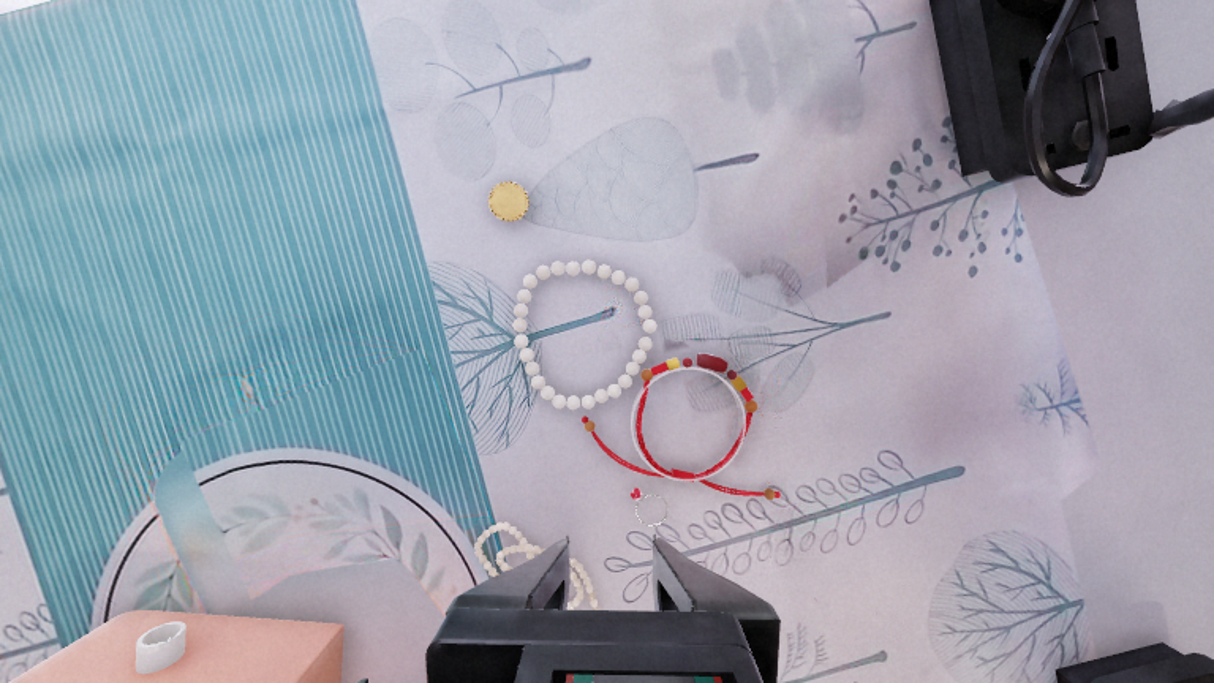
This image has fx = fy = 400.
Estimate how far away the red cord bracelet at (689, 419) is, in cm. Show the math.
True size: about 6.8 cm
Edges: (676, 480), (705, 352)
Apparent size = sqrt((705 - 676)^2 + (480 - 352)^2) = 131 px
Distance = focal length * true size / apparent size = 400 * 6.8 / 131 = 20.8 cm
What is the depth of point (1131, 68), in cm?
17.9
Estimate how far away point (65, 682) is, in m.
0.169
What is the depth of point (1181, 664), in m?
0.203
